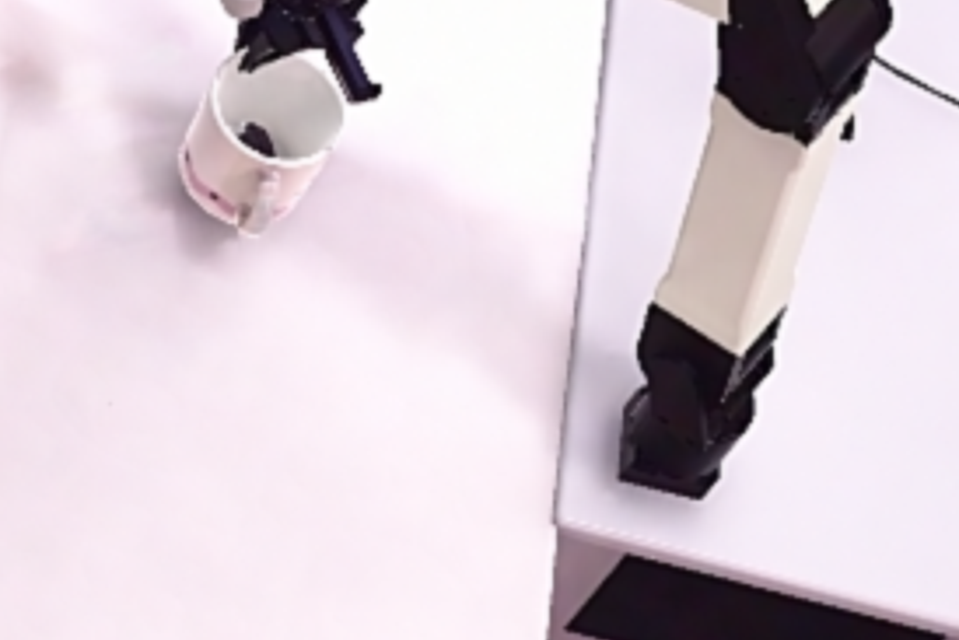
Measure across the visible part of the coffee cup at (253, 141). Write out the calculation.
Physical size ~ 11.1 cm
Endpoints: (206, 212), (308, 60)
Size in the image = sqrt((308 - 206)**2 + (212 - 60)**2) = 183 px
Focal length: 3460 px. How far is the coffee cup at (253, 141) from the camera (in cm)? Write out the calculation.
Depth = focal length * physical size / size in the image = 3460 * 11.1 / 183 = 209.9 cm
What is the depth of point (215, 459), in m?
2.020
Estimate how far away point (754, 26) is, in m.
1.774
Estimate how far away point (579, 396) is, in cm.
212.0
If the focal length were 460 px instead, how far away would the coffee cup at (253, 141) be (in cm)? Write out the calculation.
Depth = focal length * physical size / size in the image = 460 * 11.1 / 183 = 27.9 cm
